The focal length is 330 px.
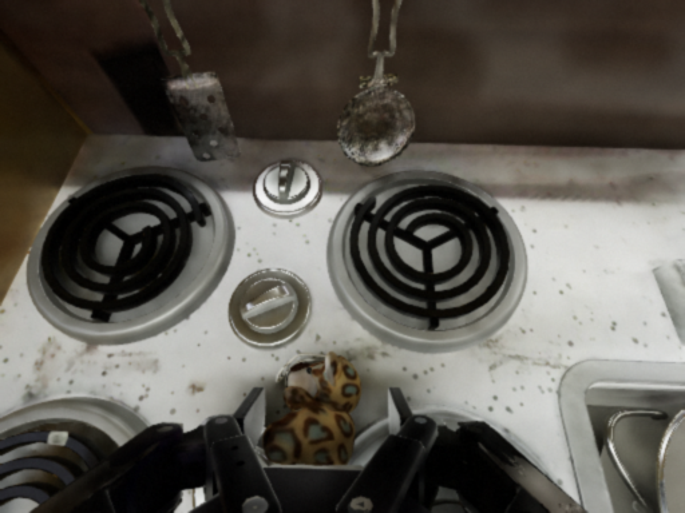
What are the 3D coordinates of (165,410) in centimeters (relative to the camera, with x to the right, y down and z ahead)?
(-10.1, 8.8, 19.0)

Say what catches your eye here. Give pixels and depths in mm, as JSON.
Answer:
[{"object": "stove knob", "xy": [280, 182], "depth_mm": 235}, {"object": "hanging spatula", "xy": [191, 122], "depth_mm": 186}, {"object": "hanging round utensil", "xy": [389, 127], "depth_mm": 193}]

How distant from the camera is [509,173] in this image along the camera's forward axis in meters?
0.263

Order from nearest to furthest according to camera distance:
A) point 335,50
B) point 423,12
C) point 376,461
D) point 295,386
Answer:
point 376,461 < point 295,386 < point 423,12 < point 335,50

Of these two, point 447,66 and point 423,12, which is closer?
point 423,12

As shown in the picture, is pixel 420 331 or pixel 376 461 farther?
pixel 420 331

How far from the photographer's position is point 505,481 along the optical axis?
9.8cm

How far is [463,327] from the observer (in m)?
0.199

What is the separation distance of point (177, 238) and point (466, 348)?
0.205 m

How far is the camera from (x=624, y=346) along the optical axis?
0.668 ft

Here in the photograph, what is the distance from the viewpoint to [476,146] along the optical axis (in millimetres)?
275

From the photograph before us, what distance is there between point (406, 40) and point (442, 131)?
81 mm

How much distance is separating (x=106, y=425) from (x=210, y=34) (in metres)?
0.233

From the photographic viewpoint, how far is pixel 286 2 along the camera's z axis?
18.7cm

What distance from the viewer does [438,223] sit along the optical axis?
0.231 meters

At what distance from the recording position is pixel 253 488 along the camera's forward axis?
0.275 feet

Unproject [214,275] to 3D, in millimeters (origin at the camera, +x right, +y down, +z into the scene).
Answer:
(-84, 13, 218)

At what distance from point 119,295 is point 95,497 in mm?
156
